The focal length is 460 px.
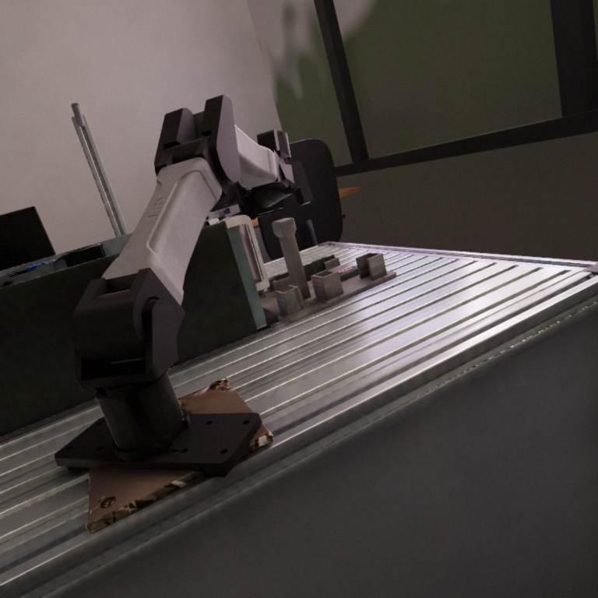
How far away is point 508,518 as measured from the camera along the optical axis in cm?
56.9

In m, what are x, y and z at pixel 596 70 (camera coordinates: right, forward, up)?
(1.029, 1.579, 0.790)

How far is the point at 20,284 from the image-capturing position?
549mm

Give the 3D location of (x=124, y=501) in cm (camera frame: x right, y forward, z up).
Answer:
(-13.7, 35.8, -15.8)

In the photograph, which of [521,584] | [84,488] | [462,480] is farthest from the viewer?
[521,584]

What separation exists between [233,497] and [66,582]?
135 millimetres

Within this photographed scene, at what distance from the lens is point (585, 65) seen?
1553 millimetres

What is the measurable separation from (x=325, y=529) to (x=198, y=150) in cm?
44.0

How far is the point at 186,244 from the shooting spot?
0.487 m

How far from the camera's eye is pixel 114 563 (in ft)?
1.152

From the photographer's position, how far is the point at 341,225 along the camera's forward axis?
7.769ft

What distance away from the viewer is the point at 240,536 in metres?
0.413

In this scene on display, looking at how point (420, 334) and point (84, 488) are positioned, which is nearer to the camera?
point (84, 488)

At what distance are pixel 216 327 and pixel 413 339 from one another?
283 mm

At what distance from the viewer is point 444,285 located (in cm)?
68.7

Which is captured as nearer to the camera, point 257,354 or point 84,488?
point 84,488

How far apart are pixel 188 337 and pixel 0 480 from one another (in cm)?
26.6
